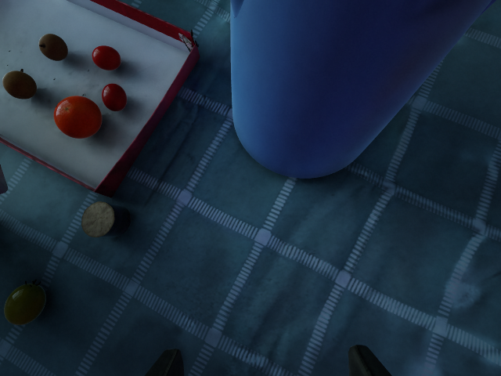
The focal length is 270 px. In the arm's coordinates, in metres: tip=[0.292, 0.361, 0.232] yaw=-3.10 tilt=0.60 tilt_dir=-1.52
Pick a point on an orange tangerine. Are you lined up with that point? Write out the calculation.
Orange tangerine: pixel (83, 114)
Spot straight below the gripper: (263, 281)
Error right in the picture ≈ -0.172 m
Error up in the picture ≈ 0.163 m
Picture right, in the arm's axes = (cos(yaw), sin(yaw)) = (cos(-3.10), sin(-3.10)) = (-0.999, -0.042)
Picture up, in the arm's axes = (-sin(yaw), cos(yaw)) = (0.042, -0.999)
Move = error right * picture right + error up * picture up = -0.172 * (-0.999, -0.042) + 0.163 * (0.042, -0.999) = (0.179, -0.156) m
Target = tip + move = (0.292, 0.361) + (0.179, -0.156) = (0.471, 0.205) m
Distance to move = sqrt(0.179^2 + (-0.156)^2) = 0.237 m
Lined up (within 0.02 m)? 0.237 >= 0.02, so no
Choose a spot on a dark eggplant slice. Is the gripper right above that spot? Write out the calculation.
Dark eggplant slice: pixel (99, 216)
Spot straight below the gripper: (263, 281)
Error right in the picture ≈ -0.148 m
Error up in the picture ≈ 0.063 m
Picture right, in the arm's axes = (cos(yaw), sin(yaw)) = (cos(-3.10), sin(-3.10)) = (-0.999, -0.042)
Picture up, in the arm's axes = (-sin(yaw), cos(yaw)) = (0.042, -0.999)
Move = error right * picture right + error up * picture up = -0.148 * (-0.999, -0.042) + 0.063 * (0.042, -0.999) = (0.150, -0.057) m
Target = tip + move = (0.292, 0.361) + (0.150, -0.057) = (0.442, 0.304) m
Distance to move = sqrt(0.150^2 + (-0.057)^2) = 0.160 m
Lined up (within 0.02 m)? 0.160 >= 0.02, so no
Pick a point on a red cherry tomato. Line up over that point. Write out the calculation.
Red cherry tomato: pixel (119, 102)
Spot straight below the gripper: (263, 281)
Error right in the picture ≈ -0.146 m
Error up in the picture ≈ 0.183 m
Picture right, in the arm's axes = (cos(yaw), sin(yaw)) = (cos(-3.10), sin(-3.10)) = (-0.999, -0.042)
Picture up, in the arm's axes = (-sin(yaw), cos(yaw)) = (0.042, -0.999)
Move = error right * picture right + error up * picture up = -0.146 * (-0.999, -0.042) + 0.183 * (0.042, -0.999) = (0.154, -0.177) m
Target = tip + move = (0.292, 0.361) + (0.154, -0.177) = (0.446, 0.184) m
Distance to move = sqrt(0.154^2 + (-0.177)^2) = 0.235 m
Lined up before moving (within 0.02 m)? 0.235 >= 0.02, so no
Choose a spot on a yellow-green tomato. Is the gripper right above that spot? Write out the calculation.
Yellow-green tomato: pixel (24, 298)
Spot straight below the gripper: (263, 281)
Error right in the picture ≈ -0.216 m
Error up in the picture ≈ -0.008 m
Picture right, in the arm's axes = (cos(yaw), sin(yaw)) = (cos(-3.10), sin(-3.10)) = (-0.999, -0.042)
Picture up, in the arm's axes = (-sin(yaw), cos(yaw)) = (0.042, -0.999)
Move = error right * picture right + error up * picture up = -0.216 * (-0.999, -0.042) + (-0.008) * (0.042, -0.999) = (0.215, 0.017) m
Target = tip + move = (0.292, 0.361) + (0.215, 0.017) = (0.507, 0.378) m
Distance to move = sqrt(0.215^2 + 0.017^2) = 0.216 m
Lined up (within 0.02 m)? 0.216 >= 0.02, so no
